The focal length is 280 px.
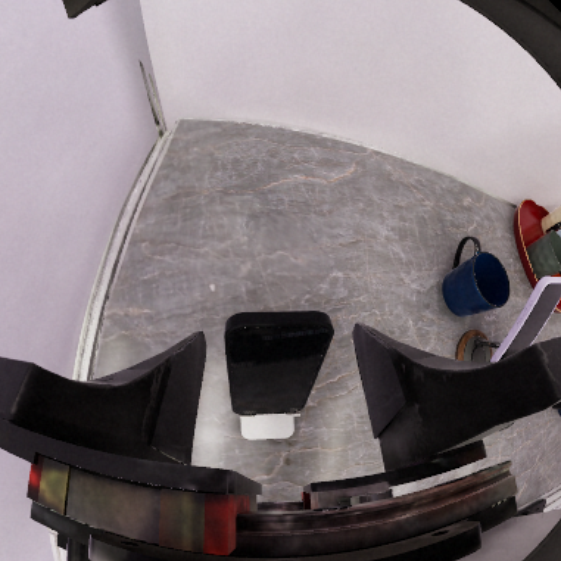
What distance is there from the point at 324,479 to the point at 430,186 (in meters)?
0.542

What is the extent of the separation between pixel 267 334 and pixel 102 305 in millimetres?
336

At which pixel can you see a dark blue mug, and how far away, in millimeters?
(464, 298), 349 millimeters

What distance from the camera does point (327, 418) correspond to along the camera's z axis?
328mm

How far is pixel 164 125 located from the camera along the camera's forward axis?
0.493 metres

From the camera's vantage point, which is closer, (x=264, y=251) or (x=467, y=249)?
(x=264, y=251)

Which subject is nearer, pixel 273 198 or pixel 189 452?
pixel 189 452

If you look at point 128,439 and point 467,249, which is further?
point 467,249

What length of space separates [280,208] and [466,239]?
11.83 inches

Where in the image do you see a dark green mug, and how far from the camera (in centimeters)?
(544, 258), 39.8 centimeters

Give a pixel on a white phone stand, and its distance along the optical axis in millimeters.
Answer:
[279, 423], 312 millimeters

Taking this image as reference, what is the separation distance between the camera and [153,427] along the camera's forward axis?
77 mm

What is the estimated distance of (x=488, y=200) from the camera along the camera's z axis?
0.499 metres

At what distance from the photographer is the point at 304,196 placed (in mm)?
427

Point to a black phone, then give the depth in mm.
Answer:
(262, 354), 194 mm

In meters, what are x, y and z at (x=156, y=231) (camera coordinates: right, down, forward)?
(-0.183, -0.074, 0.381)

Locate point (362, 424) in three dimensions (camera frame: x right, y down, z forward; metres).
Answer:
(0.113, 0.194, 0.329)

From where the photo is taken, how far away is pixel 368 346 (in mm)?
123

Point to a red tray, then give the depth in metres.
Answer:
(524, 228), 0.487 metres

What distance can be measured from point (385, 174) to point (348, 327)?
298 mm

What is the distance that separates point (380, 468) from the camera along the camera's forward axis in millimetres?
310

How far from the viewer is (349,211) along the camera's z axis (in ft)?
1.408
